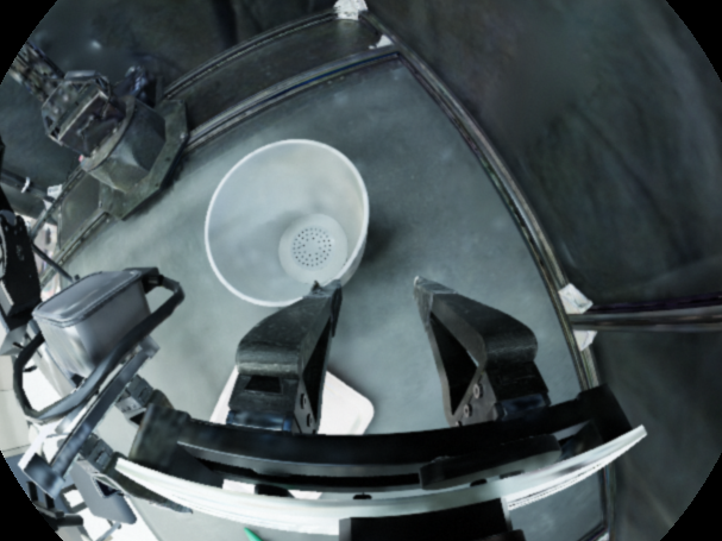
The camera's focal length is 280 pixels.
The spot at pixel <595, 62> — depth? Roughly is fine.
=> 11 centimeters
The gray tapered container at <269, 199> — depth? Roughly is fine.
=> 25 centimeters
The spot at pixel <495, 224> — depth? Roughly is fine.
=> 28 centimeters
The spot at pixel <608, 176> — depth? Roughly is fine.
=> 16 centimeters
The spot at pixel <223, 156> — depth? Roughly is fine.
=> 32 centimeters
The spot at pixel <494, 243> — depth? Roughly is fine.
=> 28 centimeters
